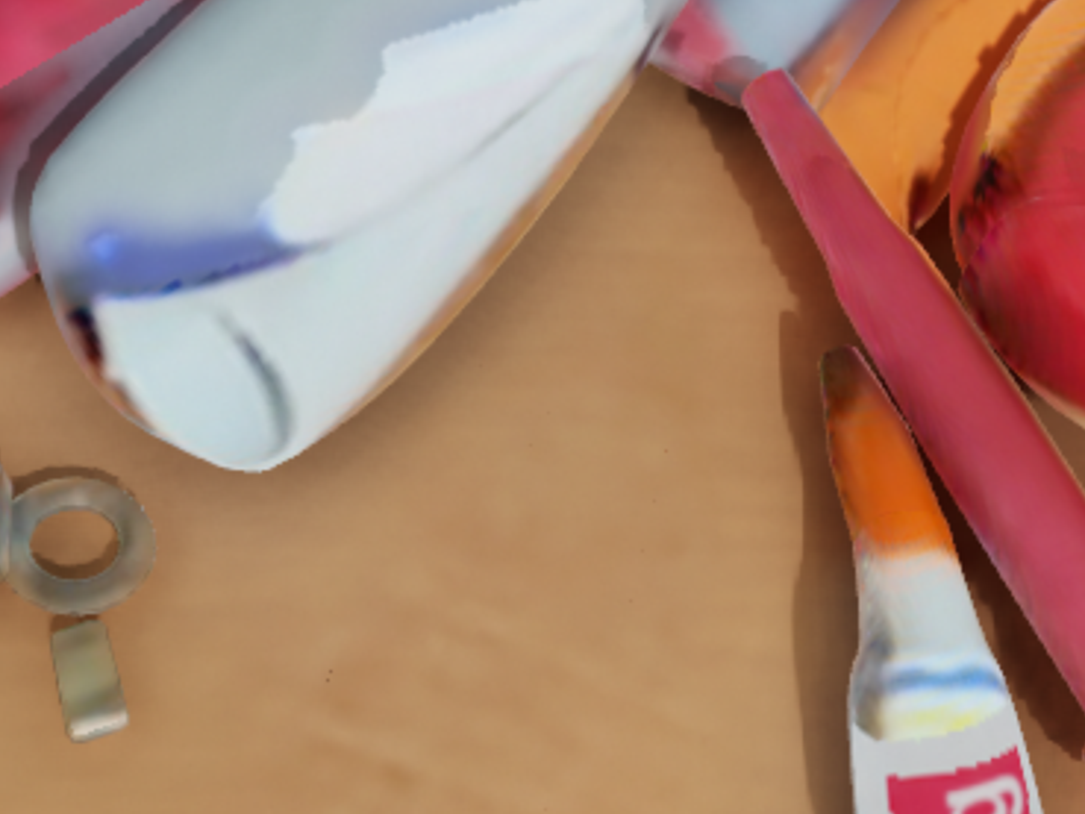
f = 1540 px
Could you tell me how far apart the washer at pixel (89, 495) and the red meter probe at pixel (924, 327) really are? 3.0 inches.
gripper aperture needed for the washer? 0.4 inches.
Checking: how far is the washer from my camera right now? 5.1 inches.
